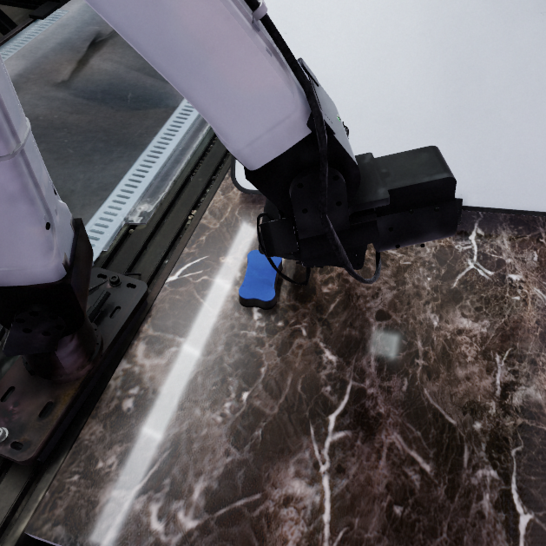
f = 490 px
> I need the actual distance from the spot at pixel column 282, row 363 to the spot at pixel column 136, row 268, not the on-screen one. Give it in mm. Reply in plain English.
Best guess: 206mm.
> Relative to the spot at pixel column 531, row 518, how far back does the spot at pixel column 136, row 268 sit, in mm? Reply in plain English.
Roughly 163mm farther from the camera.
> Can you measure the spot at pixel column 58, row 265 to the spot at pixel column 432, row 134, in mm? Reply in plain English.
About 459mm, straight-line.
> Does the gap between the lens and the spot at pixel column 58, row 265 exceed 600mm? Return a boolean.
false
